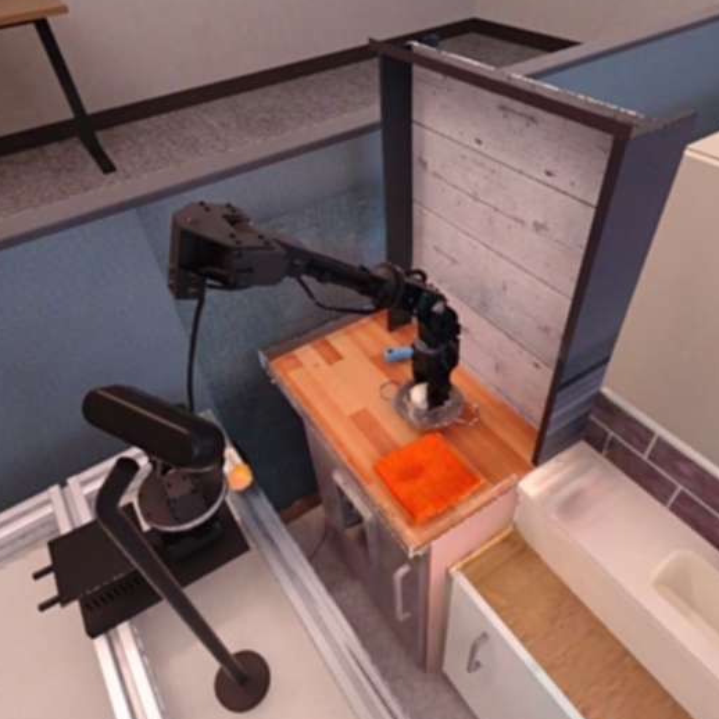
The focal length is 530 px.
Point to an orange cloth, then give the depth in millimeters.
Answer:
[429, 468], 687 millimeters

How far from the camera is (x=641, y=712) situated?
578mm

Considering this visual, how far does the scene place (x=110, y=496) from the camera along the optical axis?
1.010 ft

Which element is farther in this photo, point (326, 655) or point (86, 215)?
point (86, 215)

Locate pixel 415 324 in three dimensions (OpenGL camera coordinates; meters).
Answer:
(0.097, 0.060, -0.915)

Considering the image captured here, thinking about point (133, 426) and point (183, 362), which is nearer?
point (133, 426)

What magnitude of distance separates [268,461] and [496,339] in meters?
0.600

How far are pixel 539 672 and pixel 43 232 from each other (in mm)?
795

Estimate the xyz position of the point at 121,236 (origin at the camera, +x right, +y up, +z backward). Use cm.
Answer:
(-30.9, 15.9, -70.5)

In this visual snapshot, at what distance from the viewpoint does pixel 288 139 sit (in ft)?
2.573

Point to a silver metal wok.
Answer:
(400, 404)

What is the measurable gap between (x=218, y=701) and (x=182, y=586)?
12.8 centimetres

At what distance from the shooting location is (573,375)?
1.922 feet

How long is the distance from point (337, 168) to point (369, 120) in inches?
3.34

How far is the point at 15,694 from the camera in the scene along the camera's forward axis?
1.896ft

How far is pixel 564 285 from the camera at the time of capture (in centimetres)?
57.7

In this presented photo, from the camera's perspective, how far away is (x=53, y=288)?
0.694 m

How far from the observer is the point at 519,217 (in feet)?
1.951

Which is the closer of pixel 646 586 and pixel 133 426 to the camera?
pixel 133 426
